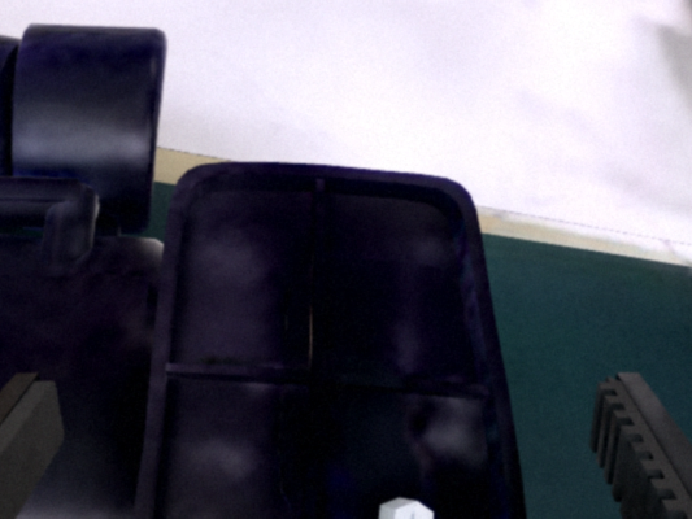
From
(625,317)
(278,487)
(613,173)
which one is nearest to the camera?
(278,487)

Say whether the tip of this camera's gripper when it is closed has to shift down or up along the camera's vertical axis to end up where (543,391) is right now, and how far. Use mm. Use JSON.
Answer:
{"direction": "down", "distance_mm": 35}

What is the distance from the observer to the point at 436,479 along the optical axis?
0.118 m

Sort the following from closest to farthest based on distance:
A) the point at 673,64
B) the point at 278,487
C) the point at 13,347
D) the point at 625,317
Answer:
1. the point at 278,487
2. the point at 13,347
3. the point at 625,317
4. the point at 673,64

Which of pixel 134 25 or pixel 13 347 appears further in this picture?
pixel 134 25

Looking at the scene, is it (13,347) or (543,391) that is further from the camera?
(543,391)

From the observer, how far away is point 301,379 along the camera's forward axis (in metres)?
0.121

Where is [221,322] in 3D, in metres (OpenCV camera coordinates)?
(-0.021, 0.011, 0.130)

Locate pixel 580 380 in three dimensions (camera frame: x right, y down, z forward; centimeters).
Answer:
(11.0, 5.7, 35.5)

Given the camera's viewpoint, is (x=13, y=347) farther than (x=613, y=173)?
No

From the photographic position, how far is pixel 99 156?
0.198 m

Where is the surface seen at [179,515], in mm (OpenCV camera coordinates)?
(-25, 39, 118)

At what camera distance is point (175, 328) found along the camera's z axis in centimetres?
13.0

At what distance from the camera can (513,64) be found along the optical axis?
15.84 inches

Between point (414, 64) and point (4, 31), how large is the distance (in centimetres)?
18.1

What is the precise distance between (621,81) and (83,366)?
1.230 feet

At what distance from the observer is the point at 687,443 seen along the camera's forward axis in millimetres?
105

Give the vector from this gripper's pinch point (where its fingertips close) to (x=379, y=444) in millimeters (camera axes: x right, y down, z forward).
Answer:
(8, 5, -6)

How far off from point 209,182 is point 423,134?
0.237 m

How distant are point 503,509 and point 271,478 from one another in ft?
0.116

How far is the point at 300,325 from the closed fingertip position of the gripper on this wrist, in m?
0.015

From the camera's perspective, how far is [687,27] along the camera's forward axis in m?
0.484

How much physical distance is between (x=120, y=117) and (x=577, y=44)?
1.023ft

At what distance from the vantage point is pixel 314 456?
11.6cm

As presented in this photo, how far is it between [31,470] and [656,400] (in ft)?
0.311

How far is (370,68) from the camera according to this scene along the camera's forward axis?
1.177ft

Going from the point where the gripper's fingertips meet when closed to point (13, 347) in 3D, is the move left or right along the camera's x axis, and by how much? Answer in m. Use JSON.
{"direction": "left", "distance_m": 0.064}
